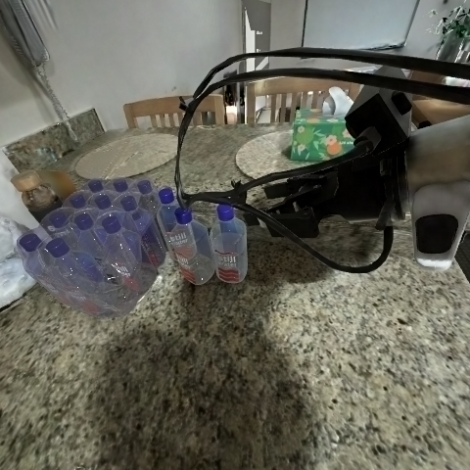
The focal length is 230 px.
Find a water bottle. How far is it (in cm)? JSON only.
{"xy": [228, 258], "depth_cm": 41.9}
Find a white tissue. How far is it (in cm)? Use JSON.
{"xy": [334, 106], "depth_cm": 54.9}
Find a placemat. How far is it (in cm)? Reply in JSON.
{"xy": [135, 159], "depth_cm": 74.1}
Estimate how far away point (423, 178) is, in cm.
18.1
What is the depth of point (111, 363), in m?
0.391
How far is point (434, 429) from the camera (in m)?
0.282
